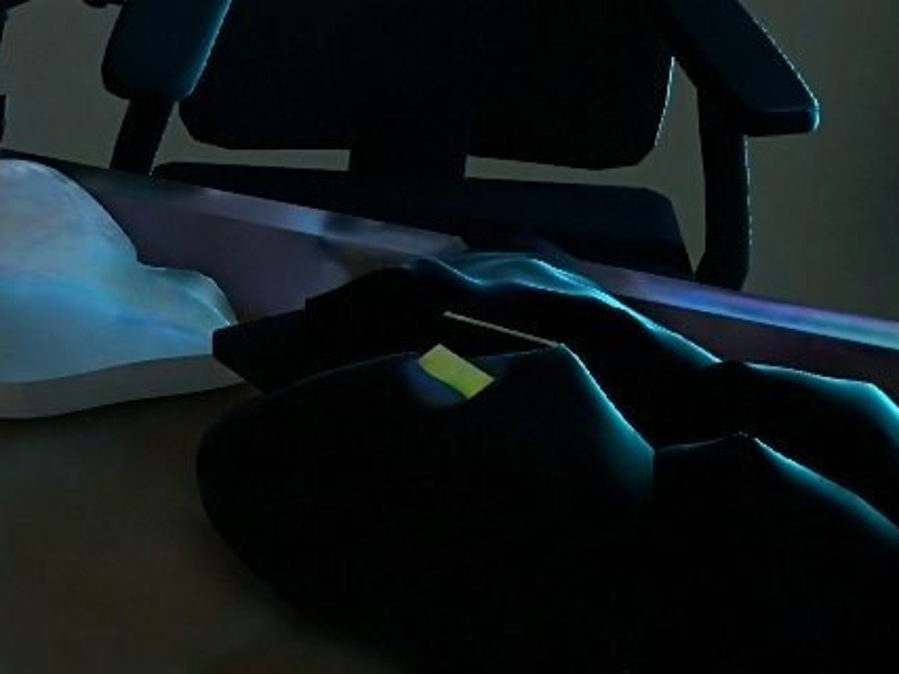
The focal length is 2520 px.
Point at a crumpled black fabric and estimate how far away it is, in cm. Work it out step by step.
Pixel: (500, 569)
Edges: (269, 394), (656, 598)
Apparent span = sqrt((656 - 269)**2 + (598 - 394)**2) = 437 px
Real span ~ 21.8 cm
Distance from the camera = focal length * real span / apparent span = 2520 * 21.8 / 437 = 125.7 cm
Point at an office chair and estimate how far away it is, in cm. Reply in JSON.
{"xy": [455, 3], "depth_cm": 194.8}
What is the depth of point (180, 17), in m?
1.812
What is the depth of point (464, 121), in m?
1.990
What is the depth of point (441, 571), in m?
1.252
